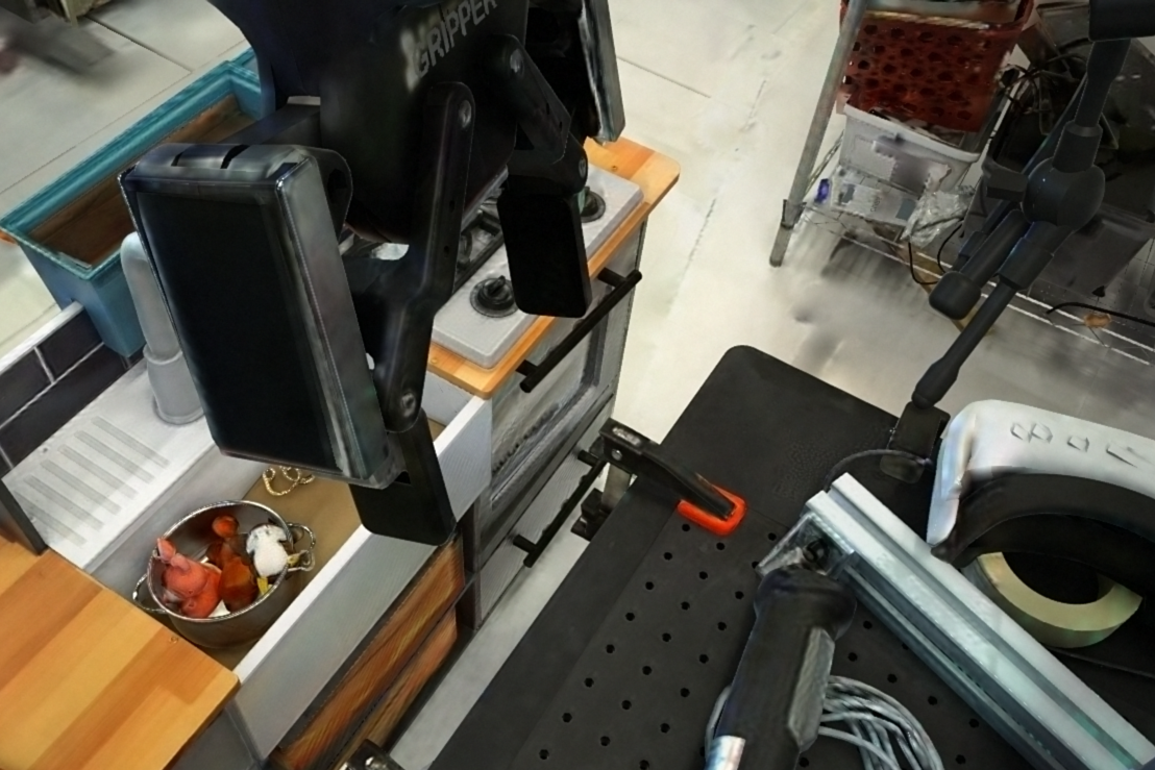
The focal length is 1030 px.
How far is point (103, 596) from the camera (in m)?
0.798
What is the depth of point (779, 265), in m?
1.875
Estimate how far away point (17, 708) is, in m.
0.742
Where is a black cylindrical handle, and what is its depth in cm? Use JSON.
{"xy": [790, 605], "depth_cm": 59.2}
